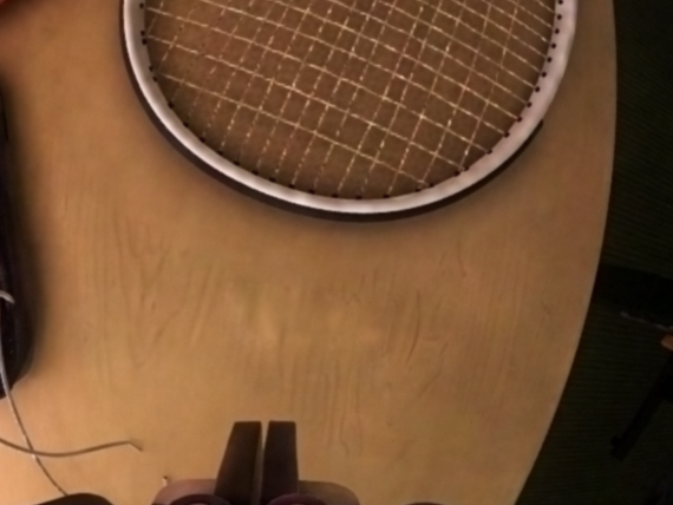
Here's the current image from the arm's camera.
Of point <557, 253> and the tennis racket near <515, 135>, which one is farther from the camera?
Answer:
Point <557, 253>.
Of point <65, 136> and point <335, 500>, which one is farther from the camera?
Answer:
Point <65, 136>.
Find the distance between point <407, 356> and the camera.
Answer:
242mm.
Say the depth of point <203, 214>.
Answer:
220mm.
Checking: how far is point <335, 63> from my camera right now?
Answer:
219mm.
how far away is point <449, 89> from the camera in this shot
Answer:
228mm.
